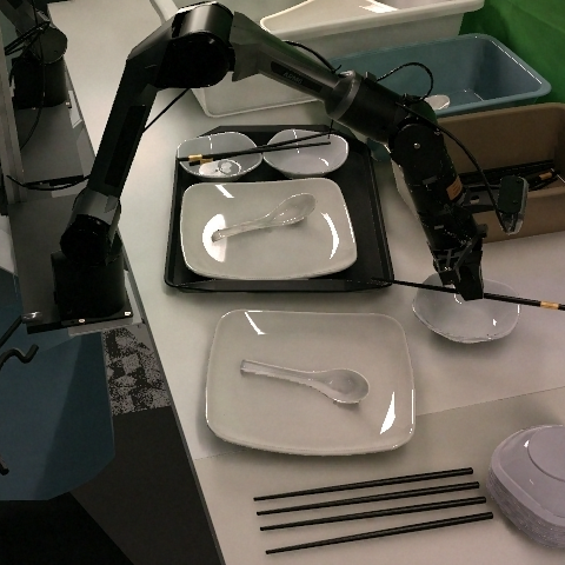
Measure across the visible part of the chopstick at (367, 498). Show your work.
Physical size ~ 23.6 cm
Endpoints: (256, 513), (478, 484)
Apparent size = sqrt((478 - 256)**2 + (513 - 484)**2) = 224 px
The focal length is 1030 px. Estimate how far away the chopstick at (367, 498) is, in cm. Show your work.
Depth = focal length * physical size / apparent size = 1030 * 23.6 / 224 = 108.5 cm
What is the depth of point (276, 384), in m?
1.222
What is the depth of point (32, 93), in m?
1.791
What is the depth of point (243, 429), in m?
1.165
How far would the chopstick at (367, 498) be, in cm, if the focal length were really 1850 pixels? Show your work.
Depth = focal length * physical size / apparent size = 1850 * 23.6 / 224 = 194.9 cm
